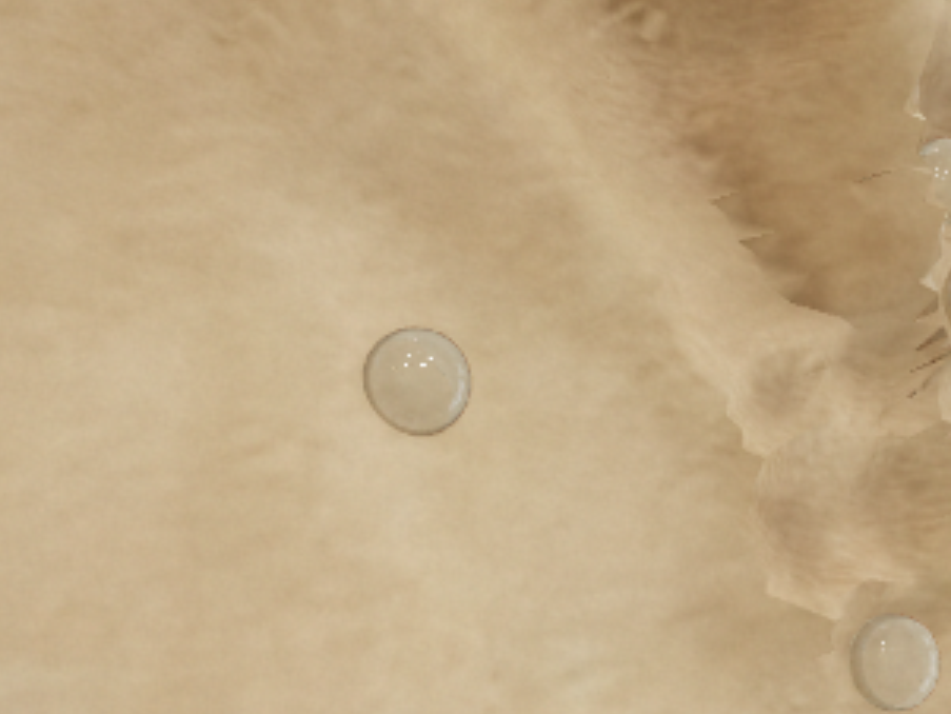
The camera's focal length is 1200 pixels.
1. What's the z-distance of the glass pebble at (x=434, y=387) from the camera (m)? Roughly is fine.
0.19 m
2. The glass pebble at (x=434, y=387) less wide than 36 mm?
yes
